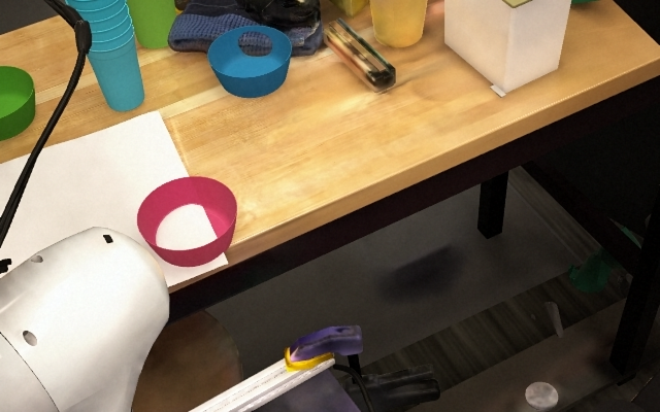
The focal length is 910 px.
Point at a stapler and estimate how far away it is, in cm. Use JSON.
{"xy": [365, 67], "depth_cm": 127.5}
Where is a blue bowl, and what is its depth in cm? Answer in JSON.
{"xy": [226, 67], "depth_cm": 132.9}
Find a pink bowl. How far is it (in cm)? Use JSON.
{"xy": [194, 187], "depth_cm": 112.6}
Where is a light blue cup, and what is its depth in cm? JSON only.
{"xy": [129, 33], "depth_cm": 120.6}
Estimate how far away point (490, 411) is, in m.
2.02
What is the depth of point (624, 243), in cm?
189.0
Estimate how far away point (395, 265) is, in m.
2.38
